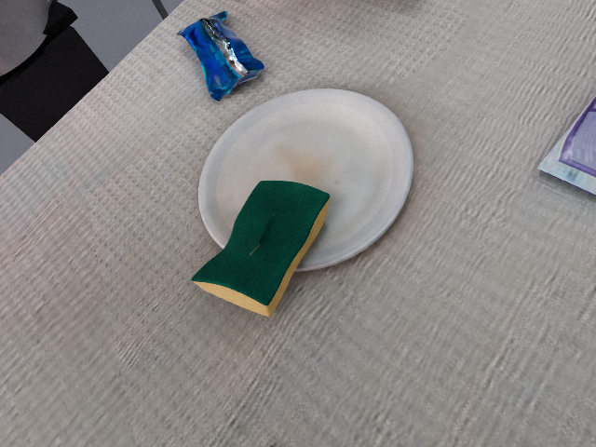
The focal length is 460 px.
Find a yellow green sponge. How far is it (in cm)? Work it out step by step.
Position in the image: (260, 249)
Edge pixels: (228, 301), (296, 182)
Size in pixels = √((296 - 228)² + (301 - 182)²) = 137 px
Physical size ≈ 9.9 cm
Depth = focal length × physical size / size in pixels = 460 × 9.9 / 137 = 33.2 cm
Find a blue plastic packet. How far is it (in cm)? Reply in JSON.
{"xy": [231, 52], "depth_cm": 44.0}
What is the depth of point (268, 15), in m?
0.493
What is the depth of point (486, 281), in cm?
30.4
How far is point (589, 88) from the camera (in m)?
0.354
